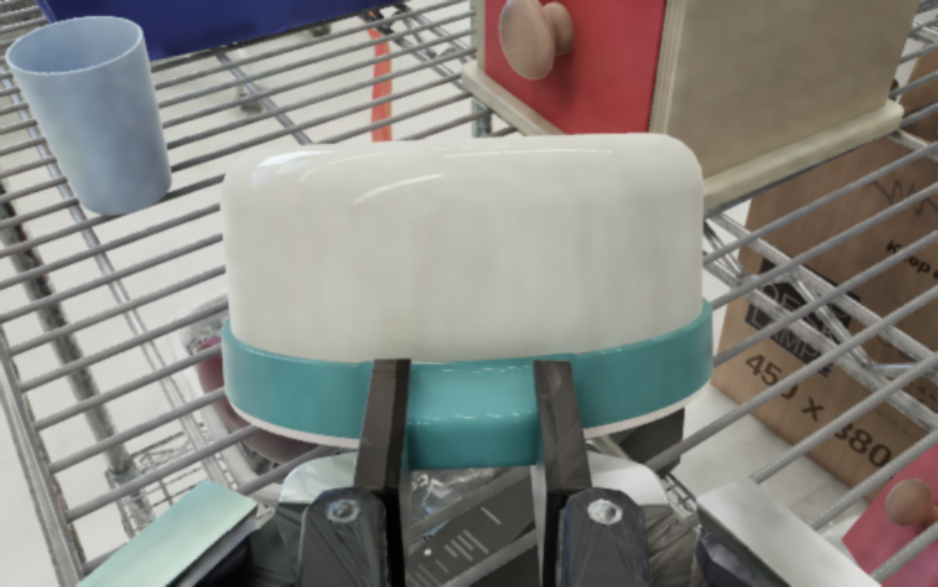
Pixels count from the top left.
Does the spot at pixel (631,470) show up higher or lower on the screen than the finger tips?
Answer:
Lower.
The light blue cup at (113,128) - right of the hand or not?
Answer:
No.
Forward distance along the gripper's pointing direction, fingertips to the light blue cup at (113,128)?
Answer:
About 17.7 cm.
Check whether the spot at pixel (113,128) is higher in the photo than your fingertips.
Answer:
Yes.
